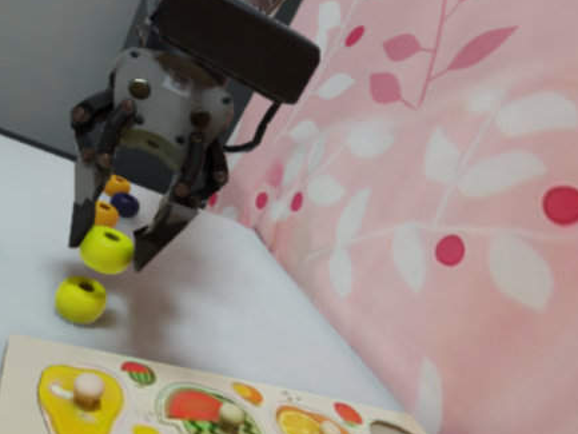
[request] Depth of the yellow-green bead at [114, 255] from the viewer? No need to be exact.
[reply] Roughly 25 centimeters
[request] How much further from the camera does the spot at [473, 359] appear to be than the spot at [275, 86]? No need to be exact.
[reply] Roughly 16 centimeters
[request] What's the camera depth reading for the spot at [107, 345]? No need to be exact.
[reply] Roughly 25 centimeters
[request] Does the spot at [86, 398] fall at a range of less than 8 centimeters from the camera? True or false?
[reply] False
[request] In this picture, how far from the camera is the spot at [252, 184]? No need to be exact.
[reply] Roughly 67 centimeters
[request] Which is at a greater distance from the camera, the spot at [232, 196] or the spot at [377, 171]?
[reply] The spot at [232, 196]
